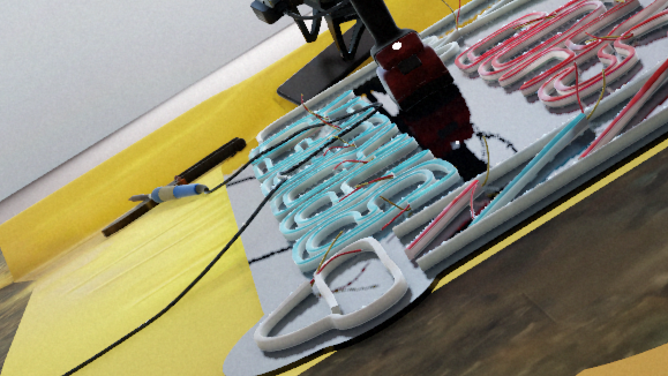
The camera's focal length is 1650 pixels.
**Question:** How far off is the spot at pixel <253, 227> from the soldering iron cable seen at <196, 280>?
**Answer:** 0.12 meters

**Question:** What's the depth to the blue soldering iron seen at <167, 192>?
**Answer:** 2.10 meters

**Question:** How far is the soldering iron cable seen at <196, 280> from me, looking through this camera?
**Answer:** 1.53 meters

**Question:** Please verify whether the lens is less than 2 meters from the spot at pixel <282, 326>.
**Answer:** Yep

**Question:** Distance from the red black cordless drill seen at <408, 80> to the blue soldering iron seen at <167, 192>?
**Answer:** 0.48 meters

**Question:** Report the depth value at the spot at pixel <465, 127>.
**Answer:** 1.50 meters

